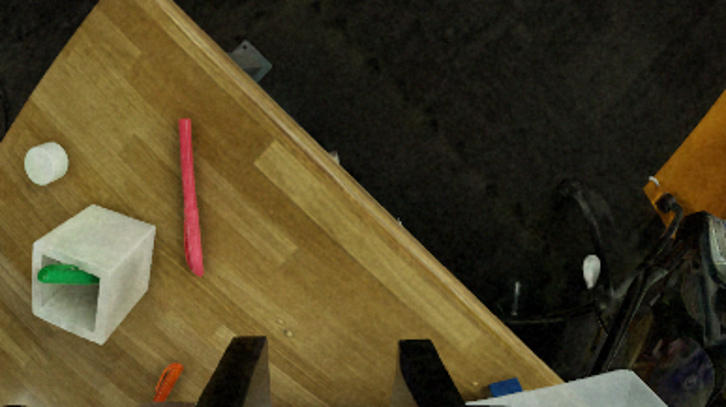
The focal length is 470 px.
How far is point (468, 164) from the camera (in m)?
1.150
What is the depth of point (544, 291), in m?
1.218
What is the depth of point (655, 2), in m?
1.067
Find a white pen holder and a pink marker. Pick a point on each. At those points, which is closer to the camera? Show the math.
White pen holder: pixel (90, 308), depth ≈ 32.7 cm
Pink marker: pixel (184, 141), depth ≈ 36.1 cm
Depths: 32.7 < 36.1
Answer: white pen holder
